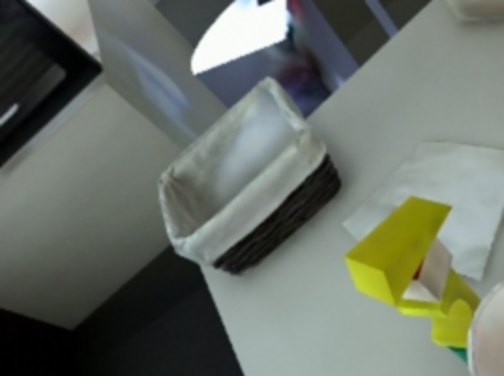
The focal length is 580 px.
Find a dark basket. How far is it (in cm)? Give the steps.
Pixel: (208, 225)
Opposite edges: (174, 249), (311, 127)
Size in pixels = √((311 - 174)² + (249 - 127)²) = 183 px
Physical size ≈ 17.7 cm
Depth = focal length × physical size / size in pixels = 580 × 17.7 / 183 = 56.1 cm
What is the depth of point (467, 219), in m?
0.486
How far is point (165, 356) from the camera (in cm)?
101.7
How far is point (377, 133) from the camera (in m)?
0.616
